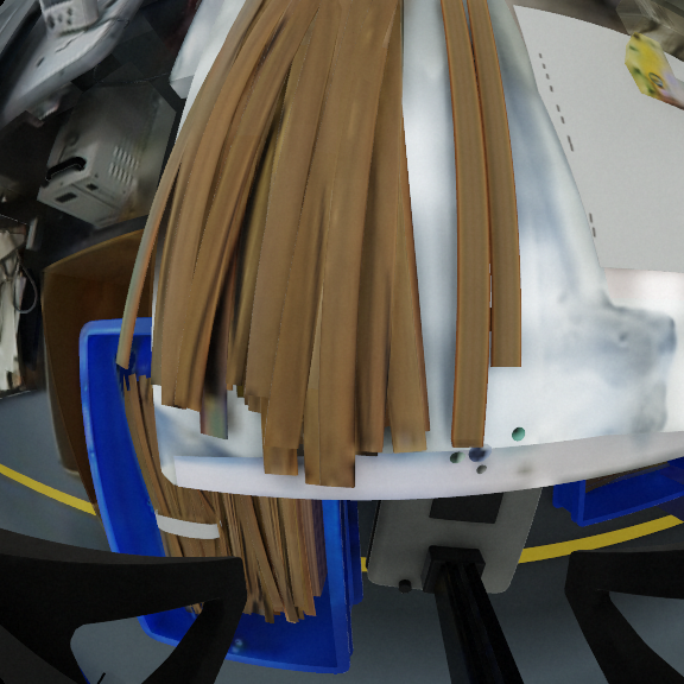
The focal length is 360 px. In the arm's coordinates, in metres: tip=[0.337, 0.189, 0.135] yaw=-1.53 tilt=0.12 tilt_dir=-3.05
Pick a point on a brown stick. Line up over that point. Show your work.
Brown stick: at (285, 207)
Spot straight below the gripper: (398, 463)
Gap right in the picture ≈ -0.059 m
Gap up in the picture ≈ 0.135 m
Picture right, in the arm's axes = (cos(yaw), sin(yaw)) = (cos(-1.53), sin(-1.53)) = (0.041, -0.999)
Picture up, in the arm's axes = (-sin(yaw), cos(yaw)) = (0.999, 0.041)
Move = gap right * picture right + gap up * picture up = -0.059 * (0.041, -0.999) + 0.135 * (0.999, 0.041) = (0.132, 0.064) m
Target = tip + move = (0.337, 0.189) + (0.132, 0.064) = (0.469, 0.253) m
Length of the move = sqrt(0.132^2 + 0.064^2) = 0.147 m
Already lined up (within 0.02 m)? 0.147 >= 0.02, so no
